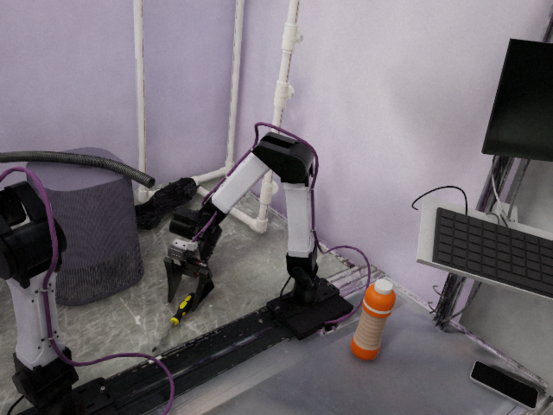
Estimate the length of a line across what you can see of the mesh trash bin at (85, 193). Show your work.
Physical size ≈ 33.0 cm
Edge pixels: (76, 164), (106, 298)
Size in pixels = √((106 - 76)² + (298 - 164)²) = 137 px
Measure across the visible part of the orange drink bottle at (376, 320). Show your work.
Physical size ≈ 5.7 cm
Edge pixels: (360, 315), (386, 323)
Size in pixels = √((386 - 360)² + (323 - 315)²) = 27 px
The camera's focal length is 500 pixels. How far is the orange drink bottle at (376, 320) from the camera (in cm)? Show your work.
Distance from the camera = focal length × physical size / size in pixels = 500 × 5.7 / 27 = 105.6 cm
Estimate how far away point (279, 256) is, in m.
1.47
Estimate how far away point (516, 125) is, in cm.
91.1
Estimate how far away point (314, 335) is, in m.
1.20
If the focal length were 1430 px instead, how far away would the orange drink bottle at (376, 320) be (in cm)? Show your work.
Distance from the camera = focal length × physical size / size in pixels = 1430 × 5.7 / 27 = 301.9 cm
